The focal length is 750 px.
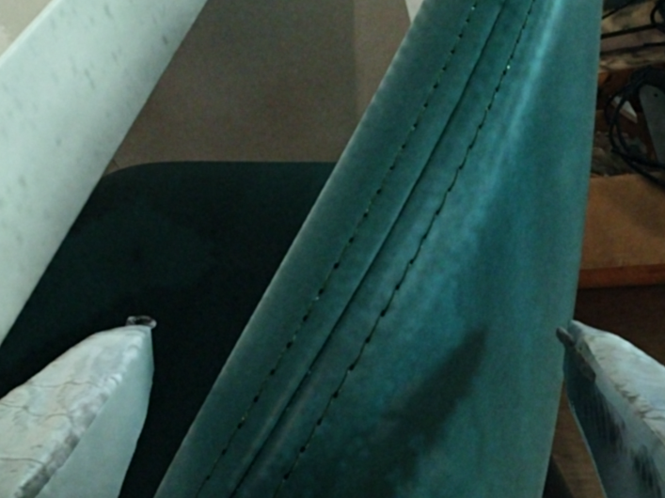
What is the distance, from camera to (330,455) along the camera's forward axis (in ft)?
0.365

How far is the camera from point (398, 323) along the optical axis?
113 millimetres

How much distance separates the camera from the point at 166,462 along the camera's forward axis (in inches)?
14.15

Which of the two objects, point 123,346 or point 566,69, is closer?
point 123,346

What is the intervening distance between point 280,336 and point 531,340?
0.089m

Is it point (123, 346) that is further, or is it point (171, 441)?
point (171, 441)

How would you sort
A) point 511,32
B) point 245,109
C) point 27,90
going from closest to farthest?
point 511,32 → point 27,90 → point 245,109

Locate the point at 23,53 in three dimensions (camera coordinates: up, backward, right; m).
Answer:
(0.045, -0.175, -0.072)

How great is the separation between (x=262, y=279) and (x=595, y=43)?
246mm

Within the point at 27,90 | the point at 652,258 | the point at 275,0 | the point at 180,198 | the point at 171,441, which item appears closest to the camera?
the point at 27,90

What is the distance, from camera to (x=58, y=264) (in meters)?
0.513

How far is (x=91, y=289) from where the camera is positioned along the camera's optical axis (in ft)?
1.563

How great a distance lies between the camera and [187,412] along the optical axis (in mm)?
377

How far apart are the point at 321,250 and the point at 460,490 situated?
2.77 inches

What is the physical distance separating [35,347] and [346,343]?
0.388 m

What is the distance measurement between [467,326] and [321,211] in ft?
0.111

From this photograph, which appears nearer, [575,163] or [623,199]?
[575,163]

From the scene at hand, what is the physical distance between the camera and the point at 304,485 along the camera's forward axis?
11.0 centimetres

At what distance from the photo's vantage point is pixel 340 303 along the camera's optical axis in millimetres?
111

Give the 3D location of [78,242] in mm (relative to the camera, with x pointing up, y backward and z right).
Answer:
(4, -528, -178)

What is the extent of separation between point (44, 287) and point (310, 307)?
16.80 inches

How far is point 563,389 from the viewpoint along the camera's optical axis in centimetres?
106.3

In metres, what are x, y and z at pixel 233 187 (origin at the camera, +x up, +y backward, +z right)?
(0.044, -0.534, -0.070)
